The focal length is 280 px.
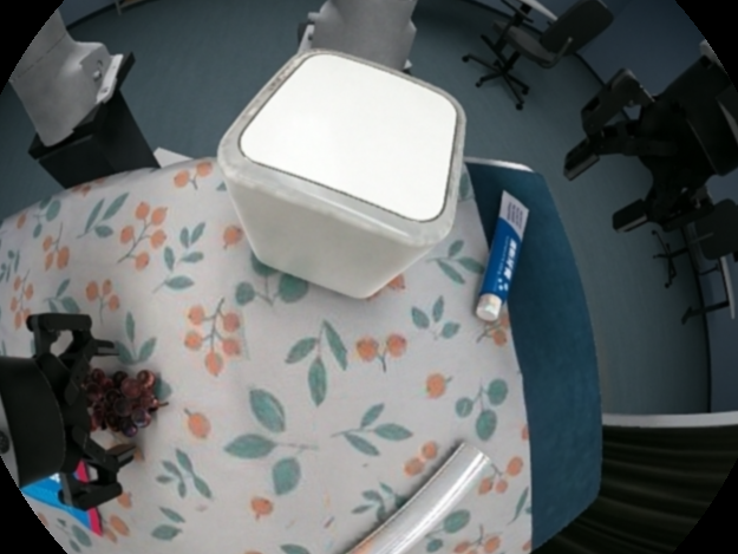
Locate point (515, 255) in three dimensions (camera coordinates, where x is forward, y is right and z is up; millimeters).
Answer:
(309, 176, 25)

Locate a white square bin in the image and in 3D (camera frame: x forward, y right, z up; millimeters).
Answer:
[389,141], at (151, 12, 79)

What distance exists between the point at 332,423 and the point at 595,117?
328 millimetres

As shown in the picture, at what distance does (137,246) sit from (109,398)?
0.526 feet

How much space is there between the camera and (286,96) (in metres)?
0.145

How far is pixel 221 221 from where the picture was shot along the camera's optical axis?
0.263 metres

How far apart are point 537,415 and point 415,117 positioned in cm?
36.1

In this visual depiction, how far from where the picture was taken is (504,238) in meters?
0.316

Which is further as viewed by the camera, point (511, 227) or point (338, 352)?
point (511, 227)

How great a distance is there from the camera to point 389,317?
0.913 ft

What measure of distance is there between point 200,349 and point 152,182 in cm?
20.5

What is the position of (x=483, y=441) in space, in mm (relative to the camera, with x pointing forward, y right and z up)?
(264, 129, -185)

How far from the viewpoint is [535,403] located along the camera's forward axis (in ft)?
0.959

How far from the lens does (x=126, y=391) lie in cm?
16.4

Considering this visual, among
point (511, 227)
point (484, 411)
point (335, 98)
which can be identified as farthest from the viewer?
point (511, 227)

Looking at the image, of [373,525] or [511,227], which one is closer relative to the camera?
[373,525]

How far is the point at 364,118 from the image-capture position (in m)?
0.152

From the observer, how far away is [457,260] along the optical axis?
31.5 centimetres
